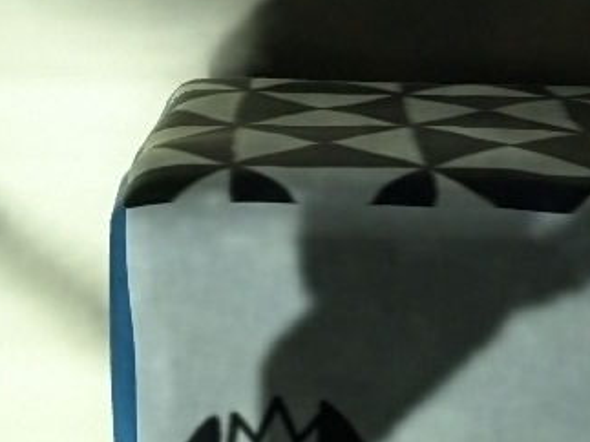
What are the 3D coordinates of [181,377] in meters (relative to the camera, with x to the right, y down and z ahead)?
(-0.015, 0.020, 0.167)

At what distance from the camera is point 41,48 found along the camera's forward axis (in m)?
0.242

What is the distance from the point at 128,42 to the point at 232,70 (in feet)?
0.066

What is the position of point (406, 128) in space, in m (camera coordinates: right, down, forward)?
(0.016, -0.013, 0.188)

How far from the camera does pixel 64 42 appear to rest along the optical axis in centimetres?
24.2

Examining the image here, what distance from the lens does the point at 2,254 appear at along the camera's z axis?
253 mm

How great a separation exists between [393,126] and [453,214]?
0.031 meters

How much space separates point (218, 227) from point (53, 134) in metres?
0.093

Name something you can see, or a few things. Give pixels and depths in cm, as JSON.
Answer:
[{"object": "square plush toy", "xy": [337, 353], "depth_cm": 16.7}]

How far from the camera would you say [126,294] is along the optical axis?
16.6cm

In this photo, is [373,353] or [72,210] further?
[72,210]

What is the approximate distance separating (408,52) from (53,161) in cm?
7.0

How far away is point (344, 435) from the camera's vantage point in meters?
0.170

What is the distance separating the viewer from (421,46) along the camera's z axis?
0.778 feet

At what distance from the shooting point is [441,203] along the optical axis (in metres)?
0.163

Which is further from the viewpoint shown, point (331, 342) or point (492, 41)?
point (492, 41)

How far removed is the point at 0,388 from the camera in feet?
0.853

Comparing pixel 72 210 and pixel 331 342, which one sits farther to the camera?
pixel 72 210
